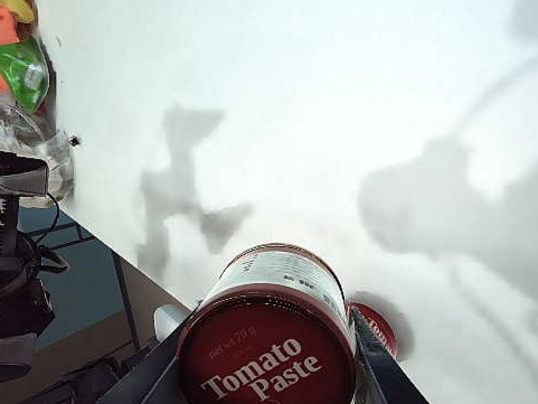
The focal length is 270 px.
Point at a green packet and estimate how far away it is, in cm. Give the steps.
Position in the image: (31, 91)
Opposite edges: (7, 85), (45, 63)
Size in pixels = √((45 - 7)² + (85 - 63)²) = 44 px
Real size ≈ 9.1 cm
Depth = focal length × real size / size in pixels = 270 × 9.1 / 44 = 55.8 cm
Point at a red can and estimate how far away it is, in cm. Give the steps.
Position in the image: (282, 330)
Opposite edges: (177, 362), (349, 335)
Size in pixels = √((349 - 177)² + (362 - 335)²) = 174 px
Real size ≈ 4.9 cm
Depth = focal length × real size / size in pixels = 270 × 4.9 / 174 = 7.6 cm
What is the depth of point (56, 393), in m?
0.386
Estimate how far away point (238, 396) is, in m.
0.078
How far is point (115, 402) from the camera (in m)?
0.063
